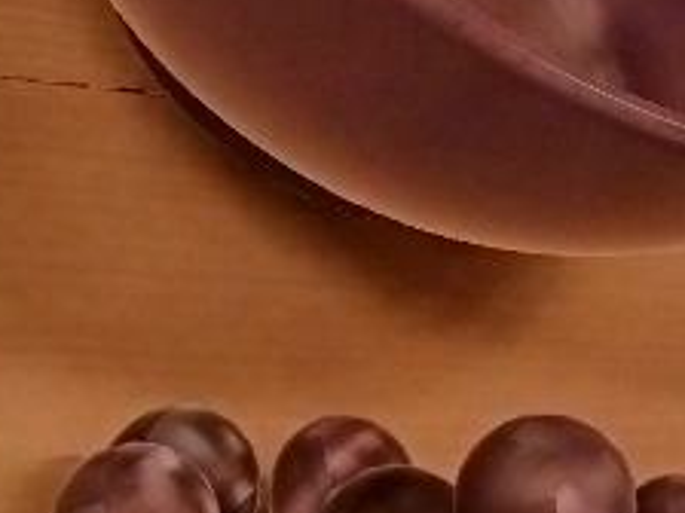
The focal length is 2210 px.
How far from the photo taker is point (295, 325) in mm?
296

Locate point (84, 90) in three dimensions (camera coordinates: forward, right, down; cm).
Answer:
(30.3, -3.5, -2.3)

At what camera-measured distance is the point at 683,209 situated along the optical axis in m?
0.265

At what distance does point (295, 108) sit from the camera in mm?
264

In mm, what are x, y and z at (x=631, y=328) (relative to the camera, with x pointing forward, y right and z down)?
(334, 44, 11)

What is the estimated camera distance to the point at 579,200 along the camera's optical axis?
0.263m

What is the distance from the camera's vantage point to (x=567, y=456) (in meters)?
0.224

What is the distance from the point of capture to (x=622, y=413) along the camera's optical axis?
1.051ft

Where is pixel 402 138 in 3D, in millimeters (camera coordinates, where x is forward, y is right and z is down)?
(259, 7, -14)

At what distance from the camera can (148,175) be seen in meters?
0.299

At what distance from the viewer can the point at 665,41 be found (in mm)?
350

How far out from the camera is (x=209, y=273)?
29.3 cm
